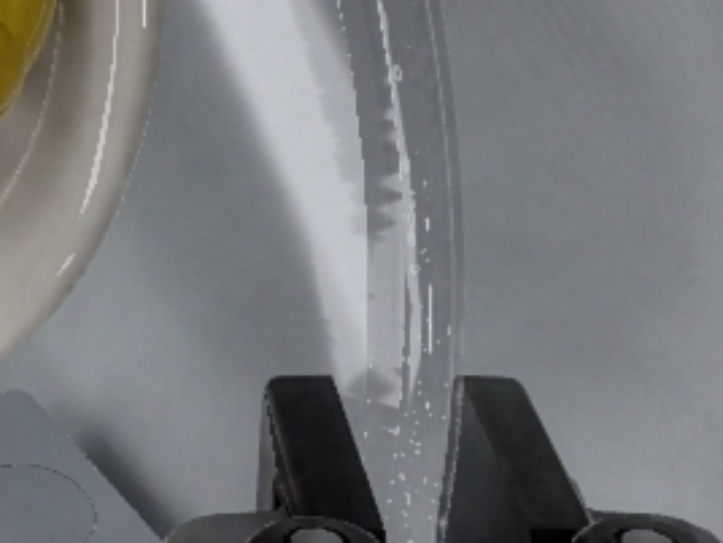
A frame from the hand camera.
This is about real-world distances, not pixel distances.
Straight-line distance, the point at (x=122, y=74) to the point at (x=578, y=336): 22cm.
The camera sees the point at (x=284, y=441) at a depth of 15cm.
The distance separating the point at (x=500, y=106) and the point at (x=284, y=441) is roughly 22cm.
Of the point at (x=122, y=74) and the point at (x=578, y=336), nearest the camera position is the point at (x=122, y=74).
The point at (x=22, y=14) is at a depth of 15cm.
The depth of the point at (x=500, y=106) is 37cm.
